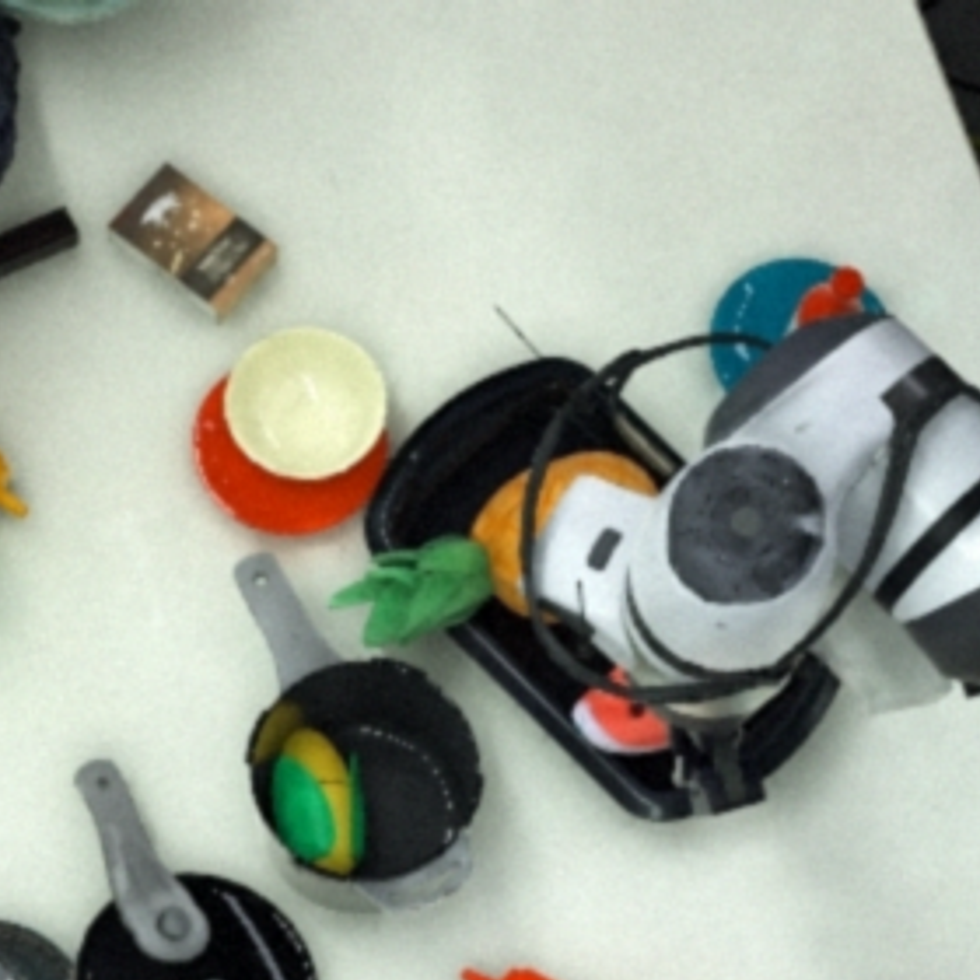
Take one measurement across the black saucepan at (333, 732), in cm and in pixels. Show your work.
Physical size ≈ 10.9 cm
Opposite edges: (248, 738), (468, 725)
Size in the image = √((468 − 248)² + (738 − 725)²) = 220 px
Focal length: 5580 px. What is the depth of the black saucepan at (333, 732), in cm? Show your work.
Depth = focal length × physical size / size in the image = 5580 × 10.9 / 220 = 276.5 cm
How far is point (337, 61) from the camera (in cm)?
295.2
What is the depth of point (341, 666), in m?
2.772
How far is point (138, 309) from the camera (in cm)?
289.8
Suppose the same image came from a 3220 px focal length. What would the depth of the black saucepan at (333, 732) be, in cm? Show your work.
Depth = focal length × physical size / size in the image = 3220 × 10.9 / 220 = 159.5 cm
